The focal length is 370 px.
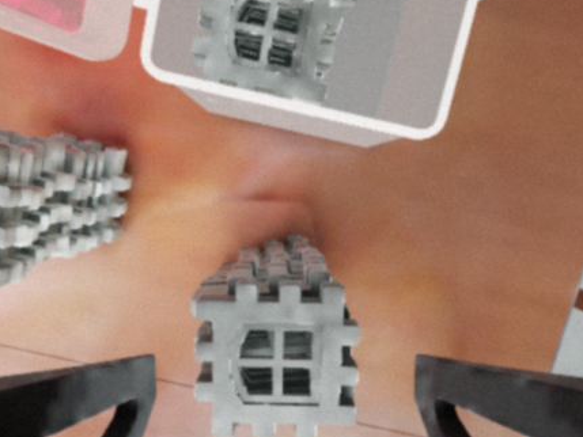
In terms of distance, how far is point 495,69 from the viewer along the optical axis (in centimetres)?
20.5

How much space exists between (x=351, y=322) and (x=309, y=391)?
0.030 meters

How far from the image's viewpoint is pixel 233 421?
12.4 cm

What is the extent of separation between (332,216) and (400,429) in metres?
0.137

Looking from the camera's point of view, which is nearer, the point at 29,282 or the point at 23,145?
the point at 23,145

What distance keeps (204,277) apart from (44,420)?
15.0 centimetres

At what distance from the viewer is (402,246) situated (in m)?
0.214

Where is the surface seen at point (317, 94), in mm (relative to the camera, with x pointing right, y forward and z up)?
(10, 144, 48)

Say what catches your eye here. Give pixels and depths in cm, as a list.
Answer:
- grey tile (49, 193): 14.5 cm
- grey grid block (325, 384): 12.3 cm

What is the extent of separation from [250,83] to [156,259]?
119 millimetres

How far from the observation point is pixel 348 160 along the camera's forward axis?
208 millimetres

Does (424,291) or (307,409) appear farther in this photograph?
(424,291)

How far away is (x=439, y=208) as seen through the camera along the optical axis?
0.212 meters

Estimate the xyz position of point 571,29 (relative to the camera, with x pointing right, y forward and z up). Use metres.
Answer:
(0.150, 0.204, 0.102)

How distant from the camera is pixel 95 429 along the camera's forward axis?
0.220 m

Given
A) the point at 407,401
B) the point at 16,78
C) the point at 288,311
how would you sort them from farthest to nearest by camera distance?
the point at 407,401 → the point at 16,78 → the point at 288,311

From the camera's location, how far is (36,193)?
0.133m

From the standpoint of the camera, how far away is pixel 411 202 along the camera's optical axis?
211 millimetres
